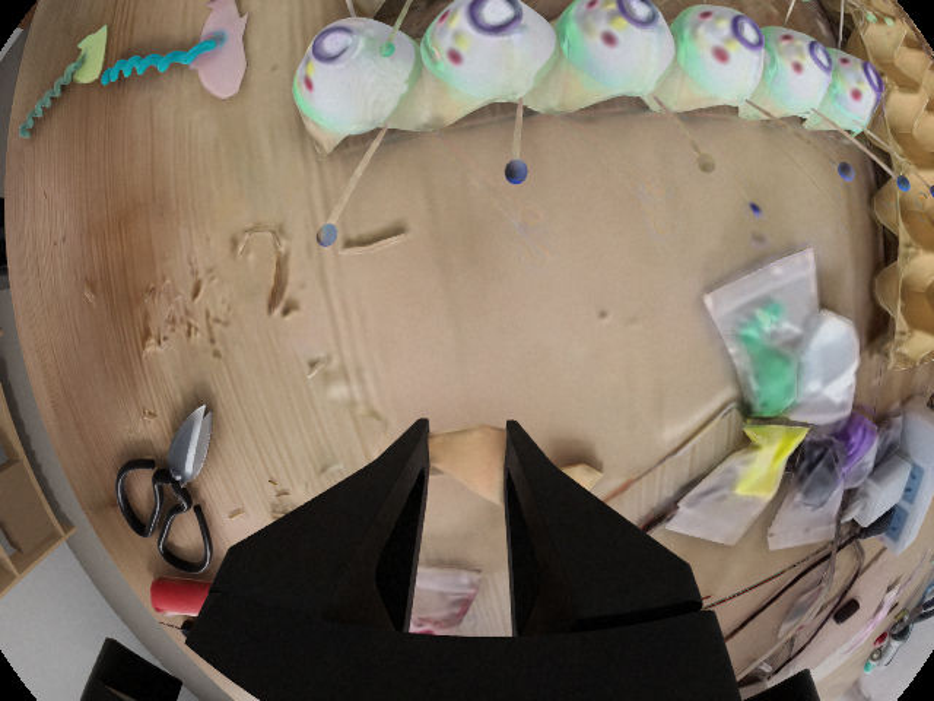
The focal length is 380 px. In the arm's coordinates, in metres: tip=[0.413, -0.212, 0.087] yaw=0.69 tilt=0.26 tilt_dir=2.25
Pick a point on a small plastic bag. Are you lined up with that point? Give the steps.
Small plastic bag: at (755, 329)
Spot straight below the gripper: (469, 393)
Offset right in the image ~ 0.125 m
Offset up in the image ~ 0.033 m
Image right, in the arm's axes = (cos(yaw), sin(yaw)) = (cos(0.69), sin(0.69)) = (0.771, 0.637)
Image up, in the arm's axes = (-sin(yaw), cos(yaw)) = (-0.637, 0.771)
Move = offset right * image right + offset up * image up = 0.125 * (0.771, 0.637) + 0.033 * (-0.637, 0.771) = (0.075, 0.105) m
Goal = tip + move = (0.413, -0.212) + (0.075, 0.105) = (0.488, -0.107) m
Length of the move = sqrt(0.075**2 + 0.105**2) = 0.129 m
Lined up (within 0.02 m)? 0.129 >= 0.02, so no
